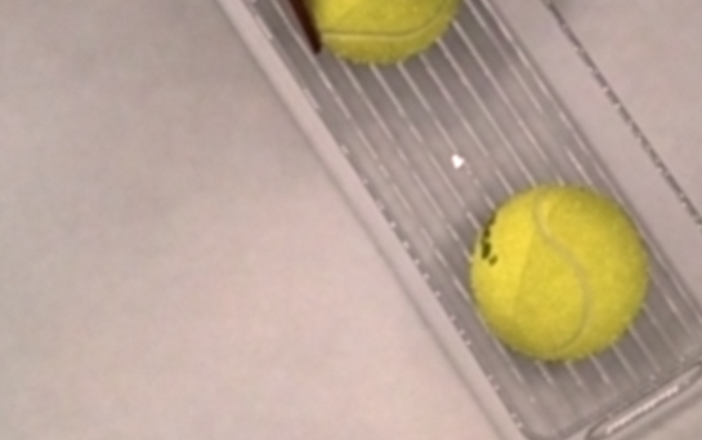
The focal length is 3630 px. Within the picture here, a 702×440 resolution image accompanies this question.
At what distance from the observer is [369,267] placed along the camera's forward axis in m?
1.403

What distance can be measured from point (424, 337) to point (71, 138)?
160 mm

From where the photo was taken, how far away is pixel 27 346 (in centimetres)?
139.5

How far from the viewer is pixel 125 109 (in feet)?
4.677

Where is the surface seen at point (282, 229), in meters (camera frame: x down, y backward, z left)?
(0.003, -1.408, 0.026)

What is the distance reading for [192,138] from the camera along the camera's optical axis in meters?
1.421

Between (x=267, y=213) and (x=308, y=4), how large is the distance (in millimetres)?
94

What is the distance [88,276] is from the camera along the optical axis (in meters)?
1.404

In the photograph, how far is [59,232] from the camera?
1.410m

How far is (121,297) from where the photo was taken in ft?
4.596

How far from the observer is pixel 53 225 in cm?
141.1

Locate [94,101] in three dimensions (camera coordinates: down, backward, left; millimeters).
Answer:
(-47, -1427, 101)
